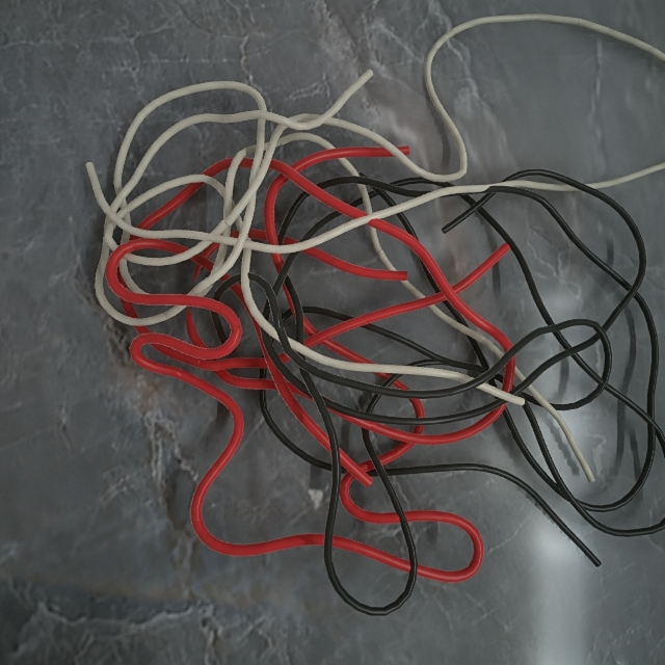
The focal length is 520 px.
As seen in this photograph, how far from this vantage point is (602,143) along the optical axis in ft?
0.584

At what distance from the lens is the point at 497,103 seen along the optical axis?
17.4 centimetres

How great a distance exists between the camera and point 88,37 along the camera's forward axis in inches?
6.16

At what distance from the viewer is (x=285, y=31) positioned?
0.544ft

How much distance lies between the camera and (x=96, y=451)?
0.473 feet

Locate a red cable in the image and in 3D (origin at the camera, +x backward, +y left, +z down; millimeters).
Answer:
(387,229), at (-138, -14, -27)

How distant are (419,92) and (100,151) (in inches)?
3.99

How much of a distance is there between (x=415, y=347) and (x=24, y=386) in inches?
4.36

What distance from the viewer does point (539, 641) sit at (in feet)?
0.513

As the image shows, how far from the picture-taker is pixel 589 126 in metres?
0.178

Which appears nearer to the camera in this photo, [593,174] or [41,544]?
[41,544]

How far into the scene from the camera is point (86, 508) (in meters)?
0.142

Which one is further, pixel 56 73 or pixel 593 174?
pixel 593 174

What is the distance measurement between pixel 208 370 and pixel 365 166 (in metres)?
0.080

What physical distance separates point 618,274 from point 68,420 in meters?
0.172

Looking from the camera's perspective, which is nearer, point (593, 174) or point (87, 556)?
point (87, 556)

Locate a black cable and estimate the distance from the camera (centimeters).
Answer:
(532, 419), 15.3 centimeters

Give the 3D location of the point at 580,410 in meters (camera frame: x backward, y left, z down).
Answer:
(-0.166, -0.079, 0.025)

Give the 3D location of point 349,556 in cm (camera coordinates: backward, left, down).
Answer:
(-15.1, -0.5, 6.5)
